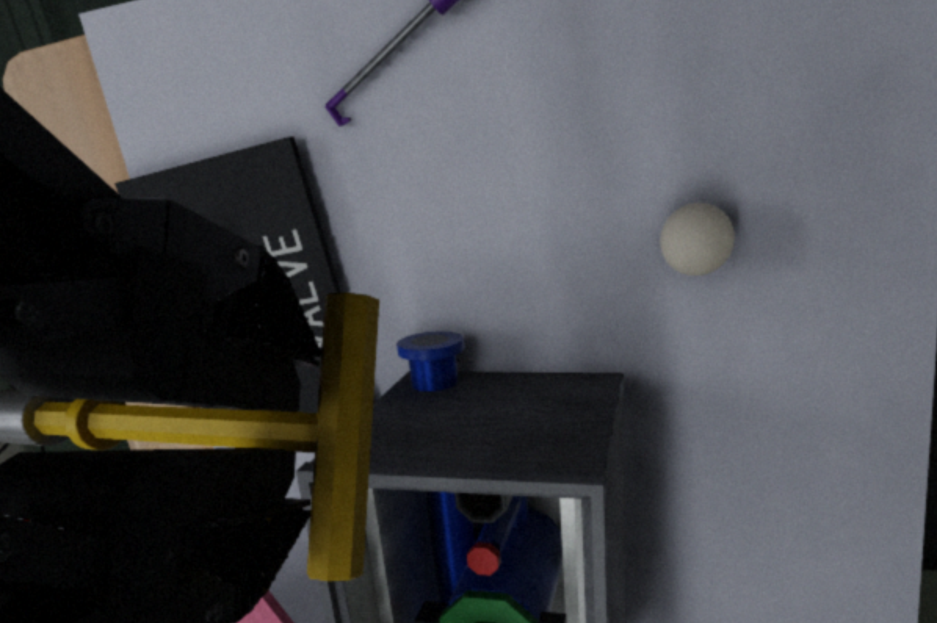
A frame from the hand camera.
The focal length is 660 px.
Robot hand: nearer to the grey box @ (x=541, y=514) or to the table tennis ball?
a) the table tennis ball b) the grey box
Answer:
a
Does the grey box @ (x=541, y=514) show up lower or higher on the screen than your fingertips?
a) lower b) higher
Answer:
a
